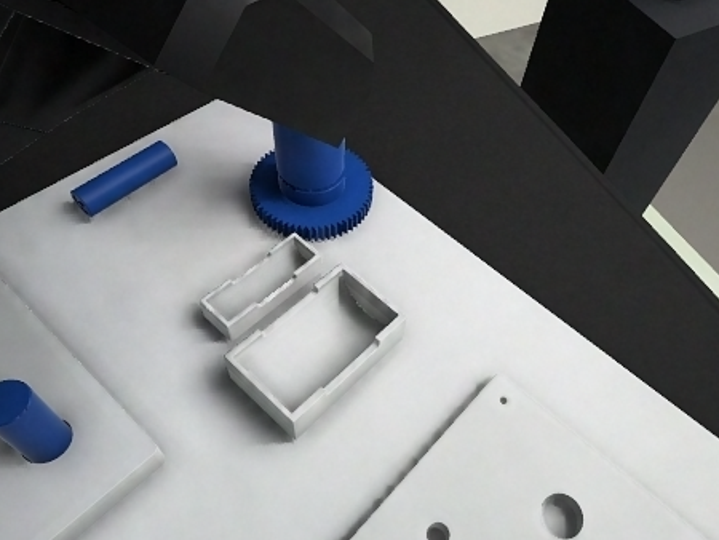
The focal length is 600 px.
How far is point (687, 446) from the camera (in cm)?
26.7
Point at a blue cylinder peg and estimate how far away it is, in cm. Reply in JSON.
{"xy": [34, 419], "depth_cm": 19.4}
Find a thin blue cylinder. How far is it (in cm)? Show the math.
Pixel: (87, 195)
Endpoints: (78, 205), (172, 151)
Span in the image = √((172 − 78)² + (205 − 151)²) = 108 px
Physical span ≈ 5.1 cm
Distance from the camera = focal length × physical span ÷ span in the image = 600 × 5.1 ÷ 108 = 28.3 cm
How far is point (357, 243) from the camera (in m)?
0.304
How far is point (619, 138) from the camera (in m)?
0.559
